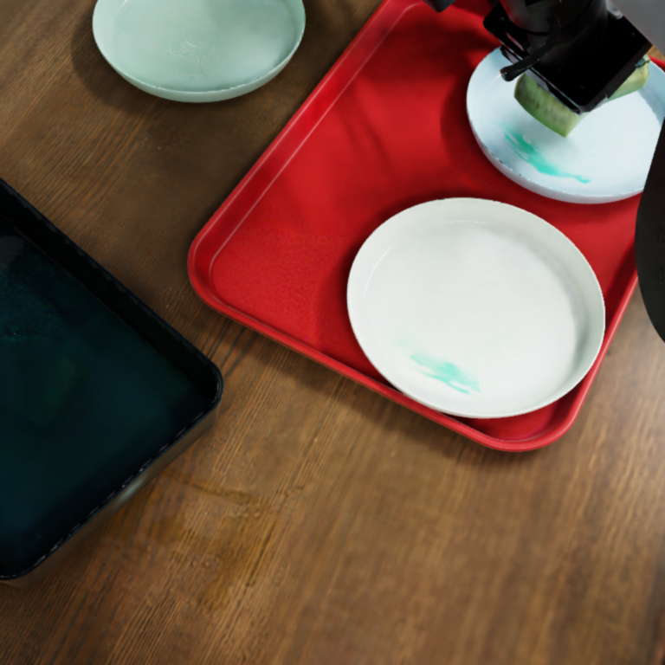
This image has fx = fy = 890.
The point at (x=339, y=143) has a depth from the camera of 0.73 metres.
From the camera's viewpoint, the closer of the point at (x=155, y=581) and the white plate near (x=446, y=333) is the point at (x=155, y=581).
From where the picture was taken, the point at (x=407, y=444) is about 0.60 metres away.
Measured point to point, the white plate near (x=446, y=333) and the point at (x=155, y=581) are 0.26 metres apart.
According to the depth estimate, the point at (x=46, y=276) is 0.65 metres from the camera.
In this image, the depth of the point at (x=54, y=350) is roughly 0.62 metres.
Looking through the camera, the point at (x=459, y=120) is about 0.75 metres away.
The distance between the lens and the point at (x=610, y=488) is 0.59 metres.
